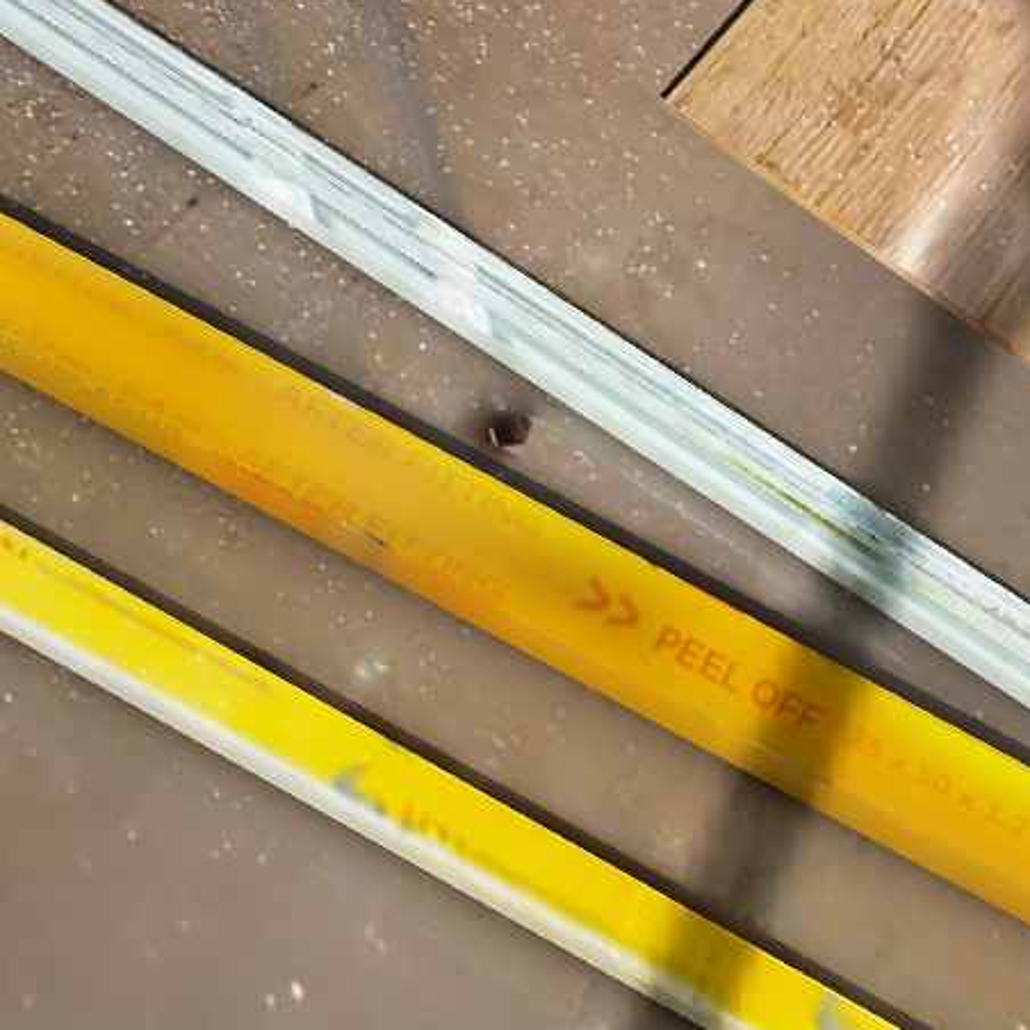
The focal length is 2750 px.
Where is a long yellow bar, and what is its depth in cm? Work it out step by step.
Location: (924, 771)
Opposite edges: (303, 530), (368, 410)
Span in the image = sqrt((368 - 303)**2 + (530 - 410)**2) = 136 px
True span ~ 5.5 cm
Depth = focal length * true span / span in the image = 2750 * 5.5 / 136 = 111.2 cm
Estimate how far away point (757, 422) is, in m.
1.17
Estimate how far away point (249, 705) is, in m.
1.06
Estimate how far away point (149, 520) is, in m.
1.10
